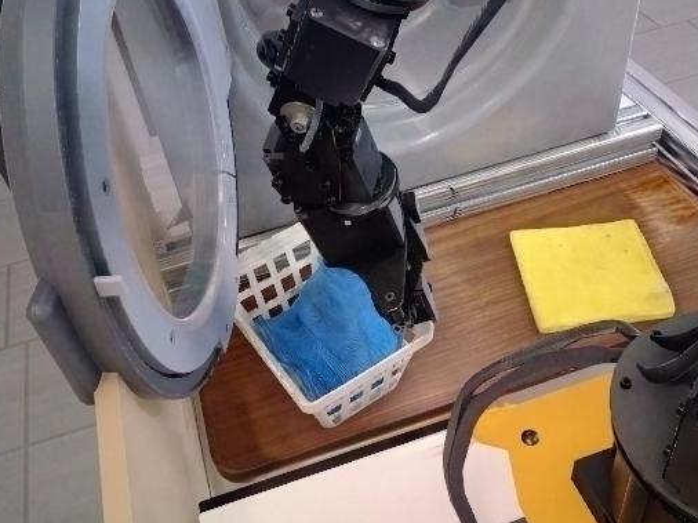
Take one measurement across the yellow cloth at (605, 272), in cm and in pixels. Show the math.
Physical span ≈ 10.2 cm
Edges: (524, 282), (656, 266)
Apparent span = √((656 - 524)² + (282 - 266)²) = 133 px
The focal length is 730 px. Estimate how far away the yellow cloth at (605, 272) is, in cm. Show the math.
Depth = focal length · physical span / apparent span = 730 · 10.2 / 133 = 56.0 cm
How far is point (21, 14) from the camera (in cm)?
24.7
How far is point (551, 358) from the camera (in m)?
0.318
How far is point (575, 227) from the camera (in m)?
0.603
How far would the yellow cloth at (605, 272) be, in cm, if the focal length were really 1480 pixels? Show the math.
Depth = focal length · physical span / apparent span = 1480 · 10.2 / 133 = 113.5 cm
